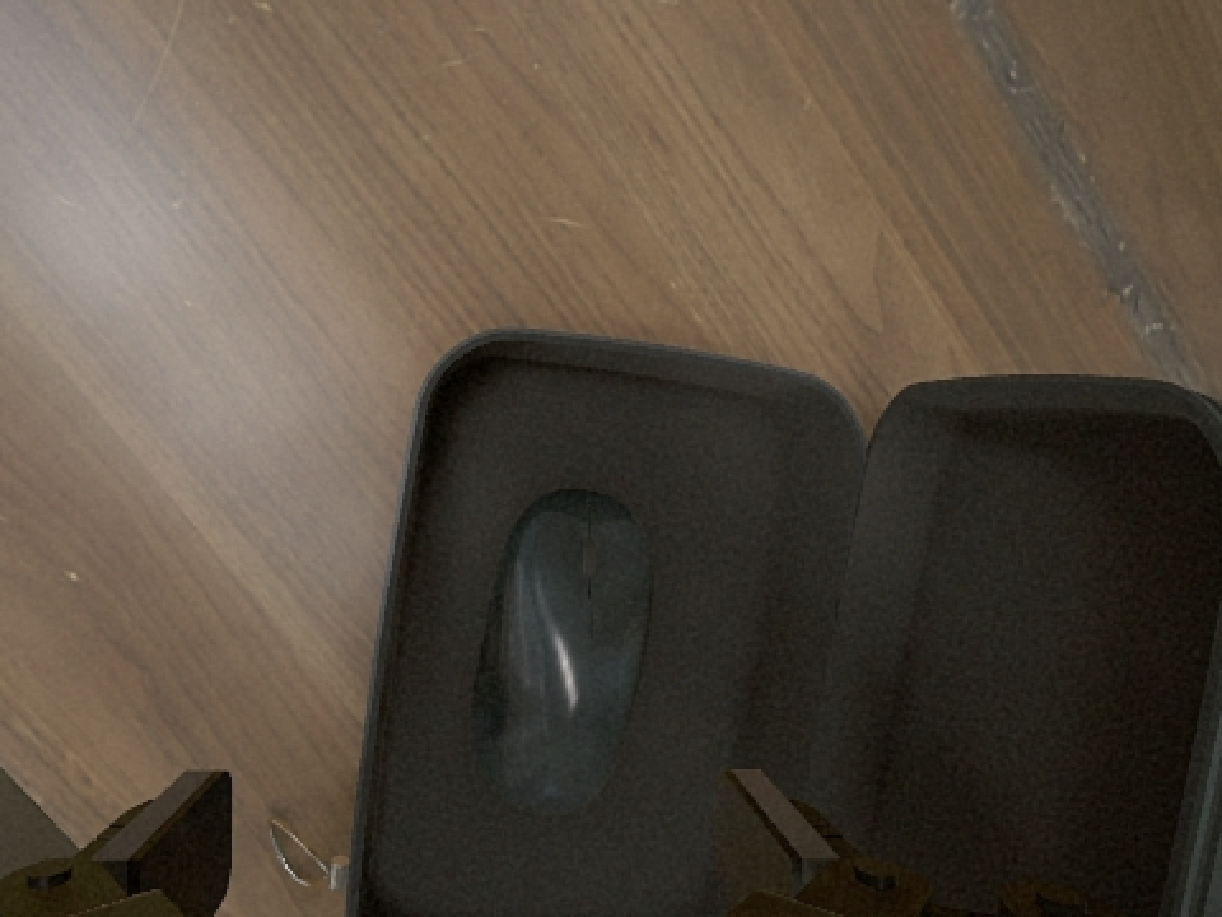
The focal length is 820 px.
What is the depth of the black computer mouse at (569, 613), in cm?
29.3
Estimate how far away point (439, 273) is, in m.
0.302
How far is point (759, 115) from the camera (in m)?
0.315
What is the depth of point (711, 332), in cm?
32.1
